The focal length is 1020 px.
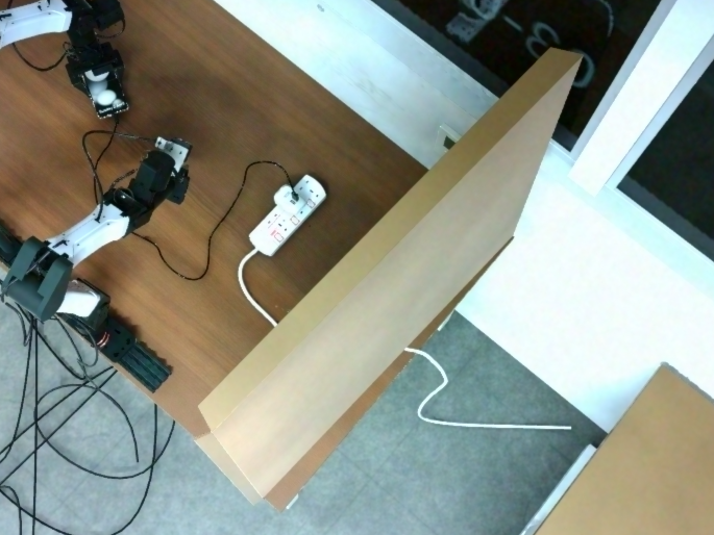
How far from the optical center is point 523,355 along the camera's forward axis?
2932 mm

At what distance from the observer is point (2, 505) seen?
9.230 ft

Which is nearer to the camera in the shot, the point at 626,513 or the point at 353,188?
the point at 626,513

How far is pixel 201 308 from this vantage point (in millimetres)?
2246

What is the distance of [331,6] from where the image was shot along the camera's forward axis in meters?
2.082

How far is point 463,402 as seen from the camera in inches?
116.48

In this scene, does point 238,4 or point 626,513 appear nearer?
point 626,513

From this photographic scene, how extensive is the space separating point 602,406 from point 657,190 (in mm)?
1080

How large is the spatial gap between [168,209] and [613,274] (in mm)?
990

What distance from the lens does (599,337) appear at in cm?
244.3

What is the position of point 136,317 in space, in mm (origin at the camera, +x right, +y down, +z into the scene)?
(-482, 110, 2233)

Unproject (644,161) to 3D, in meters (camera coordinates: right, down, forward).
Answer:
(0.514, -0.189, 1.820)

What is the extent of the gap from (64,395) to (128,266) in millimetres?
811

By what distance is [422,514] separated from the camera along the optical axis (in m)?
2.857

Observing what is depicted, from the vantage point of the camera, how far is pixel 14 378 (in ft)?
9.582

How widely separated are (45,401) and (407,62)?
5.003 feet

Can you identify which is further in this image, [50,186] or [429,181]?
[50,186]
